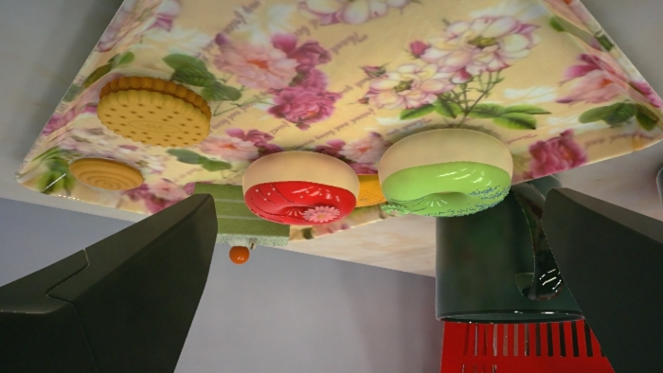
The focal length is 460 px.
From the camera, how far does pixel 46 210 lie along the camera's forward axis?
1.290 feet

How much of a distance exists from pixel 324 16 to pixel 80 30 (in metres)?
0.091

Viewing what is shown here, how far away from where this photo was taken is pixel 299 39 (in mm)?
166

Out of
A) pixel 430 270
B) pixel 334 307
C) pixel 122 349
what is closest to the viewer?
pixel 122 349

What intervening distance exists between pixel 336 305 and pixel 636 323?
1.673 feet

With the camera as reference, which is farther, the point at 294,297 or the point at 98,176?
the point at 294,297

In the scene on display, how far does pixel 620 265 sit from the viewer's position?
83mm

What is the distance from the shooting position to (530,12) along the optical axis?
0.493 ft

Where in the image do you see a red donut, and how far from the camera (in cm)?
[301, 177], 24.2 cm

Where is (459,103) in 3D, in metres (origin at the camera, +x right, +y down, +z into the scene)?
(0.058, -0.037, 0.205)

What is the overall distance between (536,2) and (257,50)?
0.097 m

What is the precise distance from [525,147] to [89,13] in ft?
0.687

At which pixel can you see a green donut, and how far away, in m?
[457,164], 0.213 m

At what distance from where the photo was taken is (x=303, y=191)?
0.243 metres

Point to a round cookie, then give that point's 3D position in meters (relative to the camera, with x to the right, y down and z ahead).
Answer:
(139, 119), at (-0.083, -0.029, 0.201)

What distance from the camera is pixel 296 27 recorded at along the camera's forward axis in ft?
0.526

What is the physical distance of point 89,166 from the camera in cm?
26.9

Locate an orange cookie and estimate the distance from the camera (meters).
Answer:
(113, 176), 0.276 meters

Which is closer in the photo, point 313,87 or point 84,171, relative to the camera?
point 313,87

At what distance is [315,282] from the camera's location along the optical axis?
1.836 ft

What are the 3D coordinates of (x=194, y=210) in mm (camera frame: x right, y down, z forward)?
(-28, 5, 96)
